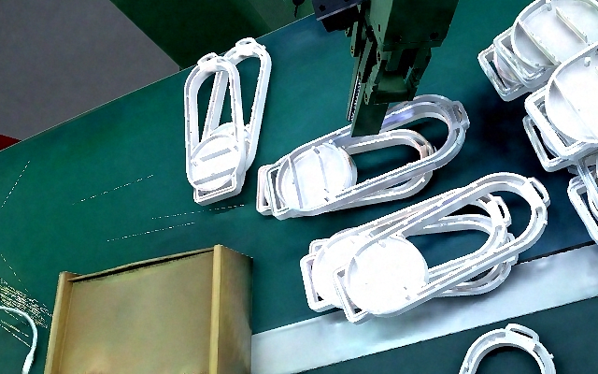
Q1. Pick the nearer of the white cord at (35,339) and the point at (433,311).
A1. the point at (433,311)

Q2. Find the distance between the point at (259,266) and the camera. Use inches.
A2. 23.6 in

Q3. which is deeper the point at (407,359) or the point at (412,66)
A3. the point at (407,359)

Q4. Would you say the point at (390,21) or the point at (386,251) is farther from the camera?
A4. the point at (386,251)

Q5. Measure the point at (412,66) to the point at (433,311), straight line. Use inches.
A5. 8.1 in

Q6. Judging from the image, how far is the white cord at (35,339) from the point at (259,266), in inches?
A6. 10.3 in

